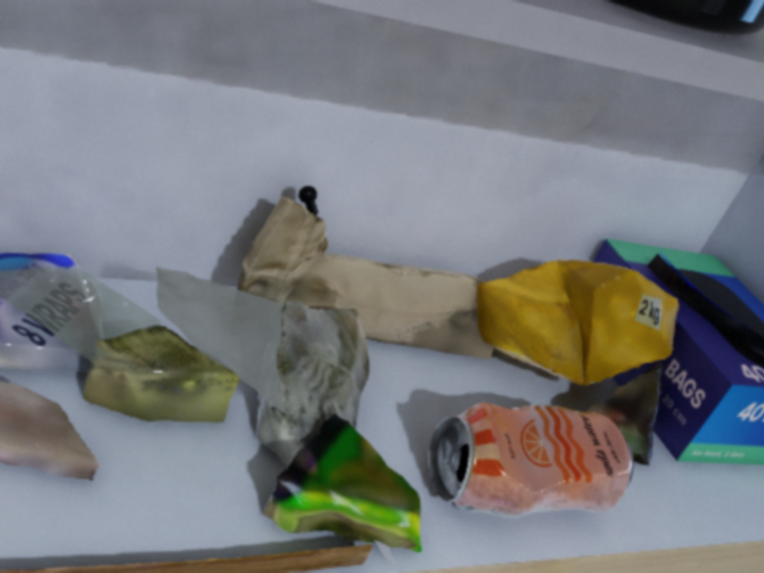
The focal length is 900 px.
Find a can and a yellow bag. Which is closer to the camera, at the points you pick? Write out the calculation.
Can: at (534, 462), depth ≈ 56.3 cm
Yellow bag: at (581, 319), depth ≈ 68.7 cm
Compare the depths: 56.3 < 68.7
Answer: can
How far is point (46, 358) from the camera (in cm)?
55.6
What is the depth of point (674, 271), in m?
0.756
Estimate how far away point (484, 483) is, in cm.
54.4
